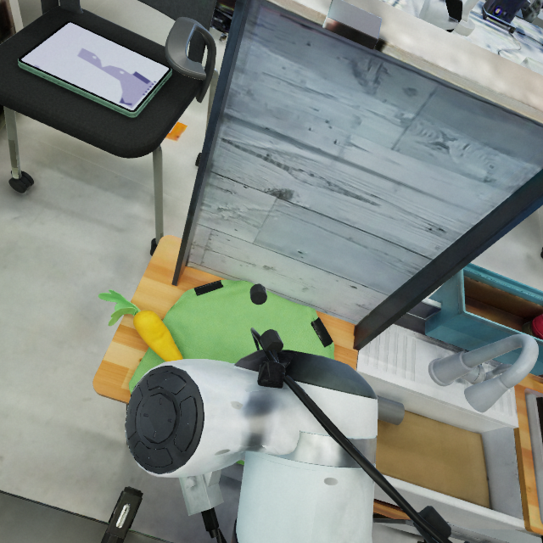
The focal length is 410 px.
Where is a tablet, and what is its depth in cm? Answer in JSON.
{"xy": [118, 67], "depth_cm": 103.2}
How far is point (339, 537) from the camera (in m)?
0.253
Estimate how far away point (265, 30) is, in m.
0.364
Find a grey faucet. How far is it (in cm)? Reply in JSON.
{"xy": [483, 400], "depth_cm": 56.5}
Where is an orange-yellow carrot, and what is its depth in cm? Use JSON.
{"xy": [157, 332], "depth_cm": 60.3}
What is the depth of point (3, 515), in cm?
37.1
